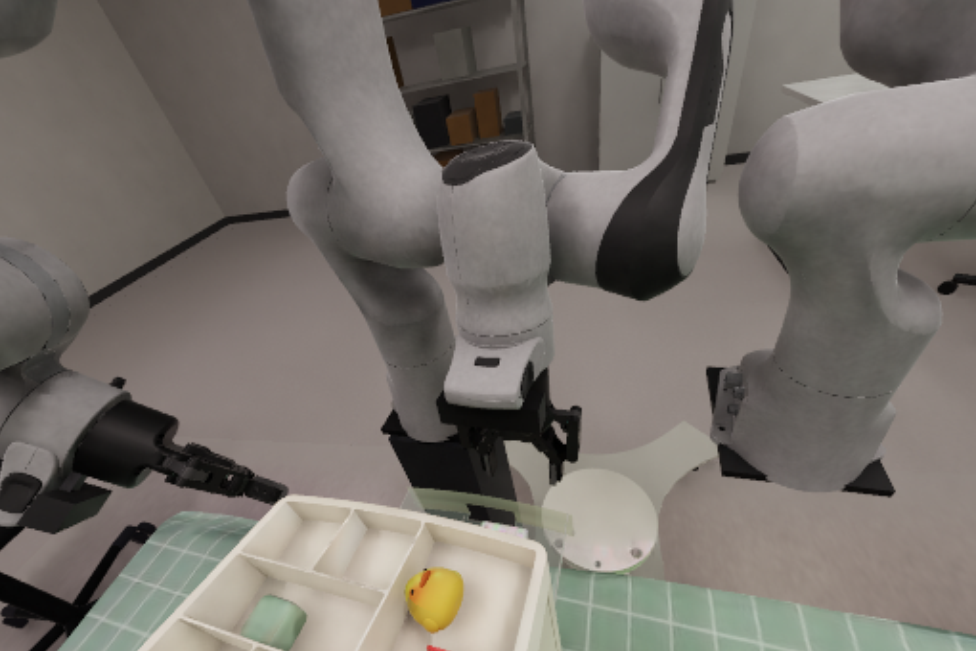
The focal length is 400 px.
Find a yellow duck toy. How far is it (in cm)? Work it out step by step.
Position in the image: (433, 613)
Endpoints: (415, 574), (455, 614)
Apparent size = sqrt((455 - 415)^2 + (614 - 574)^2) = 57 px
Physical size: about 3.4 cm
Depth = focal length * physical size / apparent size = 400 * 3.4 / 57 = 23.9 cm
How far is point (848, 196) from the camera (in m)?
0.283
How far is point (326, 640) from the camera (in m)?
0.260
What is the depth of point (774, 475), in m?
0.482
